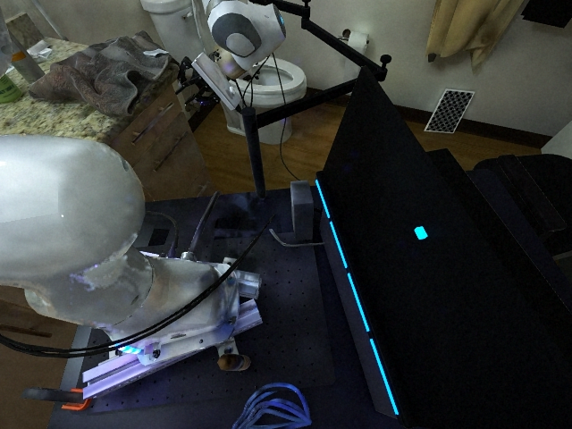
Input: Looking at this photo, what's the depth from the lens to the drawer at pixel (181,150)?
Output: I'd say 1.004 m.
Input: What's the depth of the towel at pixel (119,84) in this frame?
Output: Close to 0.695 m.
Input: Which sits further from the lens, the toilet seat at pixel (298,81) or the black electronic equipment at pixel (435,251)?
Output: The toilet seat is farther.
